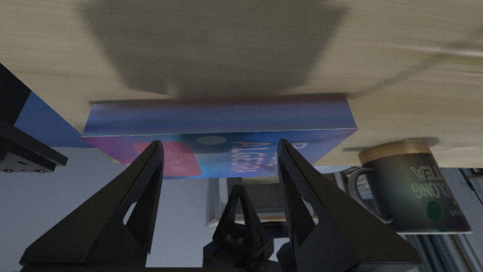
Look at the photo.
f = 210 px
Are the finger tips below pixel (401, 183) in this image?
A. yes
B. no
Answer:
B
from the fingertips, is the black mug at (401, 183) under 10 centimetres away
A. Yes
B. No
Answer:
B
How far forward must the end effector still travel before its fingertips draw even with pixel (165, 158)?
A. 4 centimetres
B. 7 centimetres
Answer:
A
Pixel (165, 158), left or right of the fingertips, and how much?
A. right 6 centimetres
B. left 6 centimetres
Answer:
B
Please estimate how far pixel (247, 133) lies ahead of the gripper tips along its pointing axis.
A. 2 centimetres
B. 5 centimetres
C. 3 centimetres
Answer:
A
